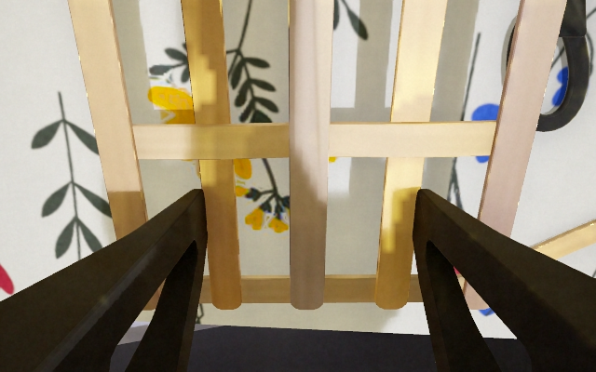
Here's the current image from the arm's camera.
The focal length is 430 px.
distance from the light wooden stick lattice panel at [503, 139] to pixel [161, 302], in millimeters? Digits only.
95
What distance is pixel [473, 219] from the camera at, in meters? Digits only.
0.094
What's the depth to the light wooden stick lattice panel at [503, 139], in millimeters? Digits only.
111
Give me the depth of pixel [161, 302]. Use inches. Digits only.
4.1
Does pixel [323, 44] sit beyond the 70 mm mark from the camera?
Yes.
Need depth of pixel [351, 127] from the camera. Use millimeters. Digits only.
112
